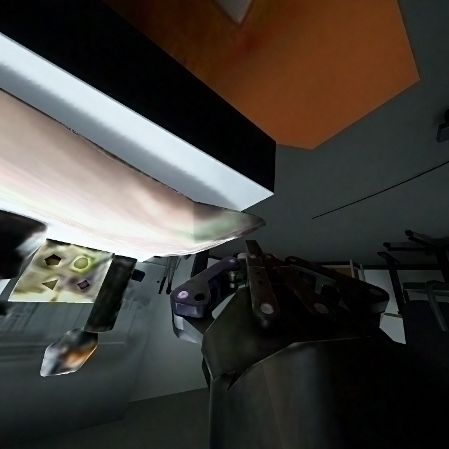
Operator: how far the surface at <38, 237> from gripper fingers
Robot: approximately 0.251 meters
